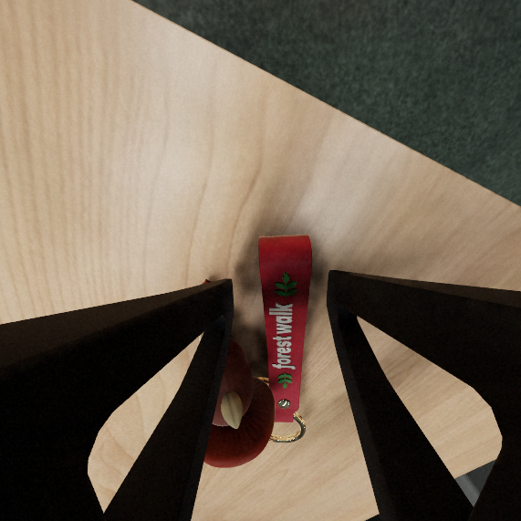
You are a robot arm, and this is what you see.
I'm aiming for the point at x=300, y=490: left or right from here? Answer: I'd say right.
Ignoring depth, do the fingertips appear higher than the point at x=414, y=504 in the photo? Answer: Yes.
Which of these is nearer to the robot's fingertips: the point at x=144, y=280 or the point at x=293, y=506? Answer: The point at x=144, y=280 is the closer one.
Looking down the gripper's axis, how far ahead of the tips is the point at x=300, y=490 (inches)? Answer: About 1.9 inches along the axis.
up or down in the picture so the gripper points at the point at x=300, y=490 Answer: Shift down.
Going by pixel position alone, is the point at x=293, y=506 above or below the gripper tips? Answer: In the image, the point at x=293, y=506 is below the gripper tips.
